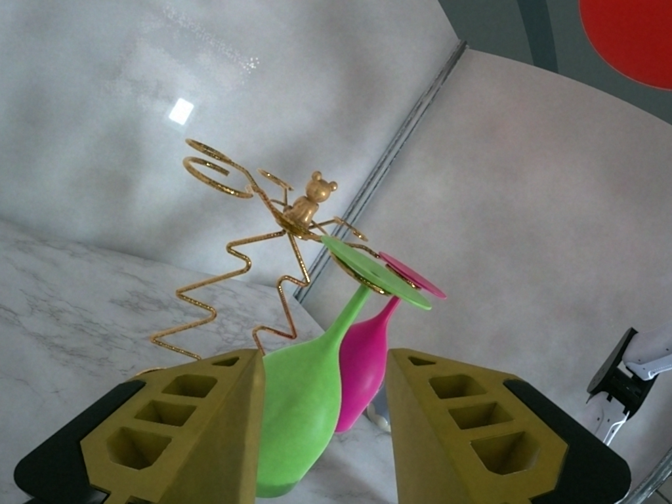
**From this vantage point, how far off is the gold wine glass rack located at [296, 218]? Give it in mm. Digits only.**
281

**does point [581, 15] sit closer to the lens than point [75, 298] does
Return a boolean.**
True

**please estimate depth for point [602, 305]
Give it in mm. Digits only.**
533

**How much further from the lens than point [553, 355] is point [517, 106]? Give it in mm. Digits only.**
158

**Where along the depth axis is point [432, 296], counting from the camera? Give it in mm. Digits only.**
779

**What's the range from the camera to point [328, 401]? Give it in mm. Digits only.**
183

**Determine the distance from the gold wine glass rack located at [296, 218] to point [432, 296]. Give it in mm. Digits only.**
582

